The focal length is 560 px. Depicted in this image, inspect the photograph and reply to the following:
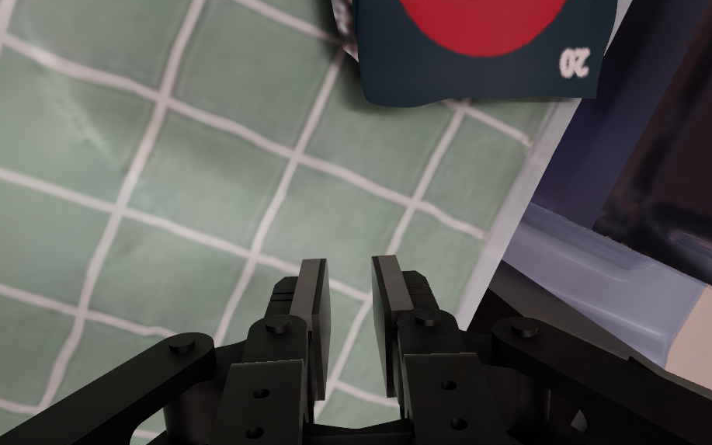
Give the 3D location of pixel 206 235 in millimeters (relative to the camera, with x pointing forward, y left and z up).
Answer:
(193, 52, -5)

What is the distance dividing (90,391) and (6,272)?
10.9 cm

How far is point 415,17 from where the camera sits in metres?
0.18

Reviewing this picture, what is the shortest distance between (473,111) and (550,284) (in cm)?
52.5

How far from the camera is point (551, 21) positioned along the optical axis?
0.635ft

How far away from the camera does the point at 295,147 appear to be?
192 mm

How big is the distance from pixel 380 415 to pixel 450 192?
9.7 cm

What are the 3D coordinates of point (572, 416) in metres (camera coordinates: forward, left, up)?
(0.267, -0.102, -0.092)

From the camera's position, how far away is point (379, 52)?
179 millimetres

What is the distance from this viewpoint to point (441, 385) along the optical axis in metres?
0.09

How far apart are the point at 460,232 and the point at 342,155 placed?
0.186 ft

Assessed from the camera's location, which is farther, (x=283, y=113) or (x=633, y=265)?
(x=633, y=265)

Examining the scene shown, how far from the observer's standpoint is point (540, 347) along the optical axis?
0.339ft

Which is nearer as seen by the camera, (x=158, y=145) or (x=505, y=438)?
(x=505, y=438)

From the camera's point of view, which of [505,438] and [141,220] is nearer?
[505,438]

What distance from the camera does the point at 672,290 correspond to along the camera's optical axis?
2.410 ft

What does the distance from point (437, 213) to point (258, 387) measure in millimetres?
138

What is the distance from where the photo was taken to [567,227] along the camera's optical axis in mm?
634

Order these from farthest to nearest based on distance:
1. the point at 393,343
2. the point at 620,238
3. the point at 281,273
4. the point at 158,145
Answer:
the point at 620,238, the point at 281,273, the point at 158,145, the point at 393,343

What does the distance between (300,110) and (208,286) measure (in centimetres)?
7.0

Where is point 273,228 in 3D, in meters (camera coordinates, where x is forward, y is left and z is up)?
(0.198, 0.030, -0.002)

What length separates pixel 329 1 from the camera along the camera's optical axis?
181 mm

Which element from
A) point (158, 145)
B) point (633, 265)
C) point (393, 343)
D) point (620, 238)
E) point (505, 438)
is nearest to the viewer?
point (505, 438)
